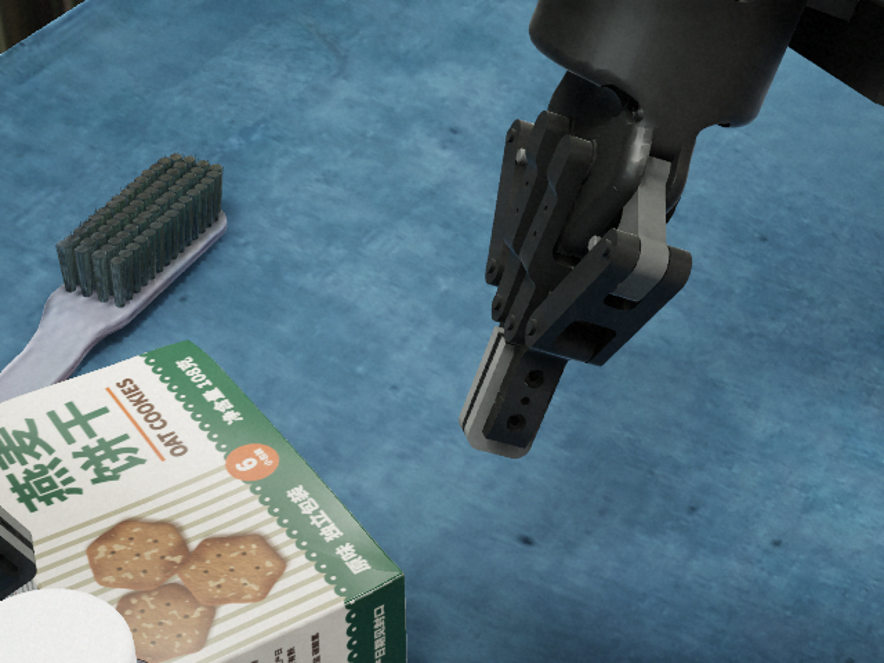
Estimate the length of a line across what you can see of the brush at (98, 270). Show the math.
Physical size ≈ 4.3 cm
Endpoints: (67, 236), (138, 313)
Size in pixels = √((138 - 67)² + (313 - 236)²) = 105 px
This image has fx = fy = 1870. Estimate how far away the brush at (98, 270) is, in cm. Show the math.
Distance = focal length · physical size / size in pixels = 1870 · 4.3 / 105 = 76.6 cm
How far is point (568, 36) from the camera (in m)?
0.541
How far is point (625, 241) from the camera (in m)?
0.524
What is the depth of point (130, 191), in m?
0.792
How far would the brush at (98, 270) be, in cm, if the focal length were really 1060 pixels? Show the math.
Distance = focal length · physical size / size in pixels = 1060 · 4.3 / 105 = 43.4 cm
